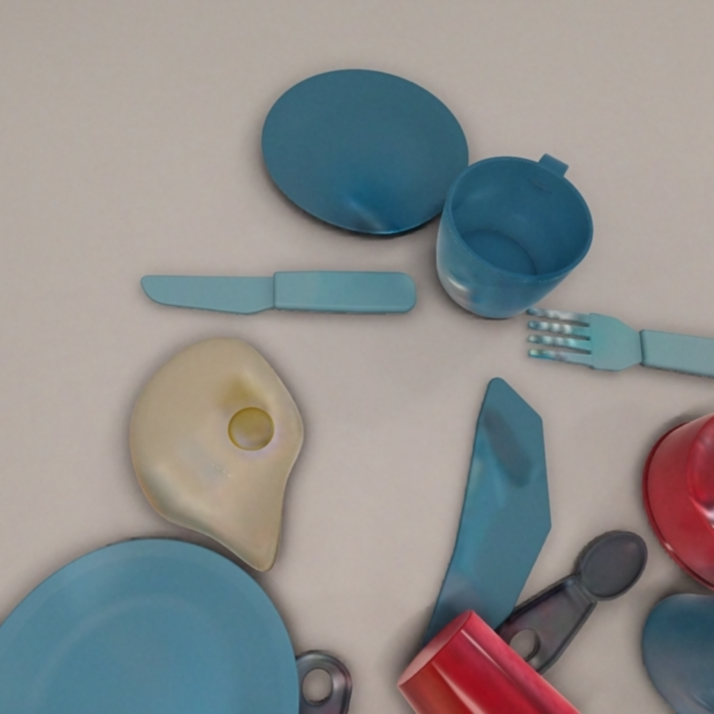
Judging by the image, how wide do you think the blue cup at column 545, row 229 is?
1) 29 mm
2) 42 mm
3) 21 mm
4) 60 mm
4
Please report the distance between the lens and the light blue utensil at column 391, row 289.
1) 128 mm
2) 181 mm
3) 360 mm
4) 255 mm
4
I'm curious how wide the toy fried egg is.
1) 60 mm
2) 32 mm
1
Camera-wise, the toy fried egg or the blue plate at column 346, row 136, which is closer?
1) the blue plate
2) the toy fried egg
2
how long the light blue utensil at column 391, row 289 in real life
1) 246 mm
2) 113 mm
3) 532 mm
2
